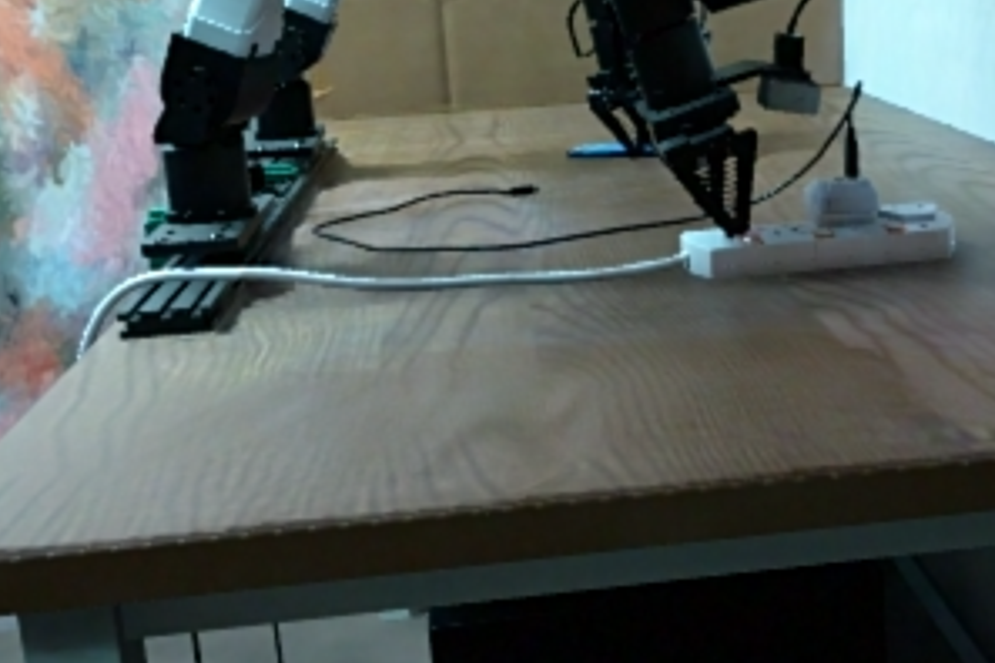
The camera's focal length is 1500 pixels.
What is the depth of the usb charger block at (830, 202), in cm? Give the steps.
Physical span: about 5.7 cm
Opposite edges: (804, 204), (877, 199)
Span in the image = sqrt((877 - 804)^2 + (204 - 199)^2) = 73 px
Depth = focal length * physical span / span in the image = 1500 * 5.7 / 73 = 117.1 cm
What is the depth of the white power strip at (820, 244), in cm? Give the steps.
Physical span: about 19.9 cm
Opposite edges: (683, 257), (954, 233)
Span in the image = sqrt((954 - 683)^2 + (257 - 233)^2) = 272 px
Depth = focal length * physical span / span in the image = 1500 * 19.9 / 272 = 109.7 cm
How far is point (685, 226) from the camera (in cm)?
128.9
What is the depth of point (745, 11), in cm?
228.8
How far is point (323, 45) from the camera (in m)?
1.623
